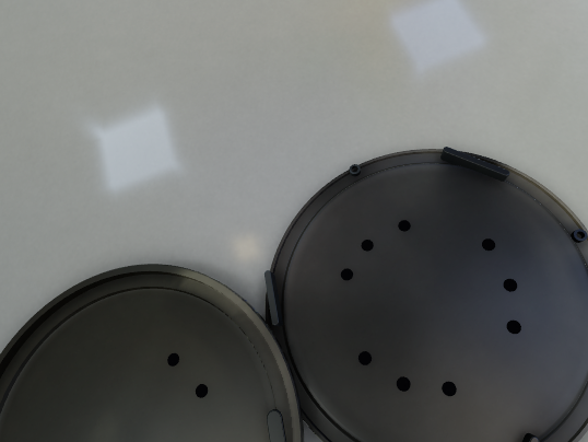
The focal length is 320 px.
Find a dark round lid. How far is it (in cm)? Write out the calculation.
Location: (369, 289)
Opposite edges: (323, 441), (562, 201)
Apparent size = √((562 - 323)² + (441 - 201)²) = 339 px
True size ≈ 20.2 cm
Distance from the camera = focal length × true size / apparent size = 320 × 20.2 / 339 = 19.1 cm
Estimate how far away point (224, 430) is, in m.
0.181
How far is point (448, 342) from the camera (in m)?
0.181
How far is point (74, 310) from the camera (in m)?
0.211
